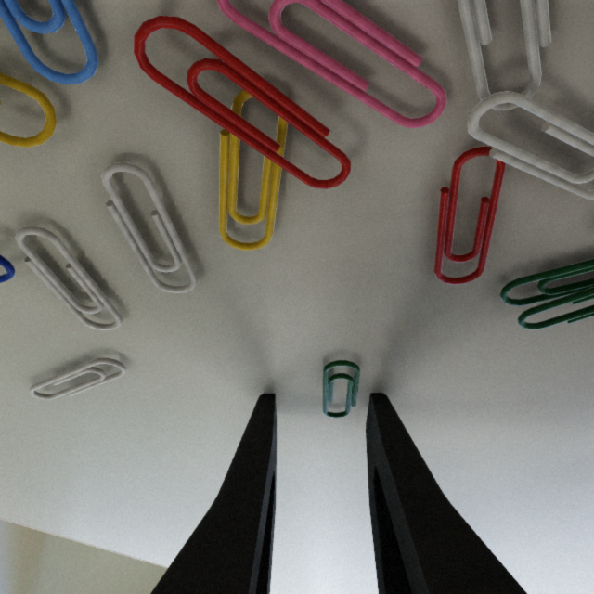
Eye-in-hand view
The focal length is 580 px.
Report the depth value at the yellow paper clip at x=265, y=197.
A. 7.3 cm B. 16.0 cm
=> A. 7.3 cm
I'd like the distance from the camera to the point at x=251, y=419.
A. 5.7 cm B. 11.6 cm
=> B. 11.6 cm
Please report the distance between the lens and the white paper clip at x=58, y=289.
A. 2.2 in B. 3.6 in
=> B. 3.6 in
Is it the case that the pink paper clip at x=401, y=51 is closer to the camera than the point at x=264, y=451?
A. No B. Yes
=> B. Yes
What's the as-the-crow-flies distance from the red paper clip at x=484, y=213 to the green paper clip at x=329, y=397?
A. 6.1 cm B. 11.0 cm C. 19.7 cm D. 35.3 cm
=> A. 6.1 cm
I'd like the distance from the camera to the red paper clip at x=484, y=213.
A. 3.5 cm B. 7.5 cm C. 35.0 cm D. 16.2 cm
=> B. 7.5 cm
